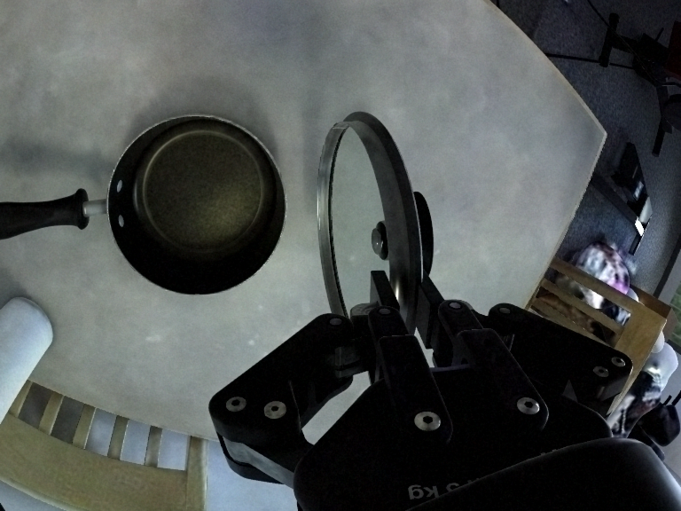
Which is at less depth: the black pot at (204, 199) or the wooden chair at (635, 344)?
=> the black pot
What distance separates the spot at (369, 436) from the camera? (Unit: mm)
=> 72 millimeters
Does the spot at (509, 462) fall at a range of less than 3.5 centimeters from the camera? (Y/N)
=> N
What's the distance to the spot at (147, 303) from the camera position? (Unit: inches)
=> 14.6 inches
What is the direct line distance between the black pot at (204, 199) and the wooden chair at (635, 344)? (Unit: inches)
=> 37.6 inches
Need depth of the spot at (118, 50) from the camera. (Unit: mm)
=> 264 millimeters
